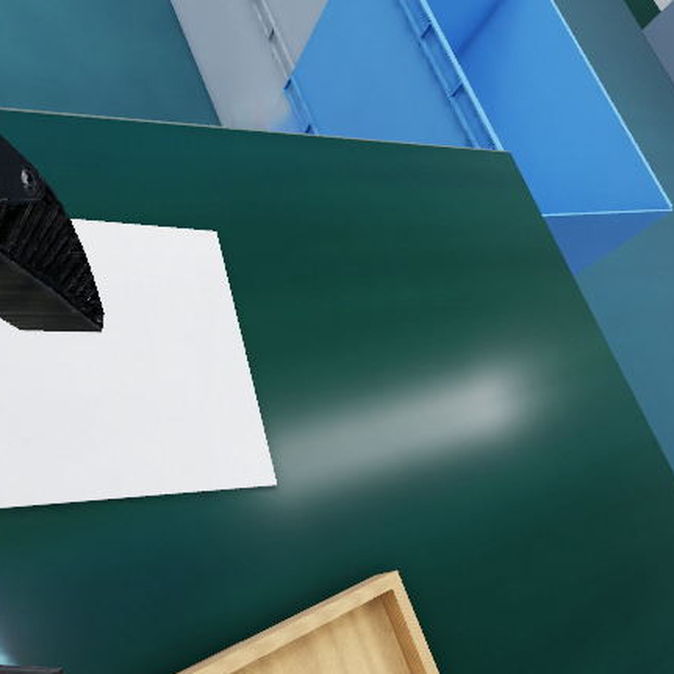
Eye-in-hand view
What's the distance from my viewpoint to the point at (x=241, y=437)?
About 35.1 cm
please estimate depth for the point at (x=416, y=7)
About 97.7 cm
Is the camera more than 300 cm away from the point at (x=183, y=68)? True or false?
False
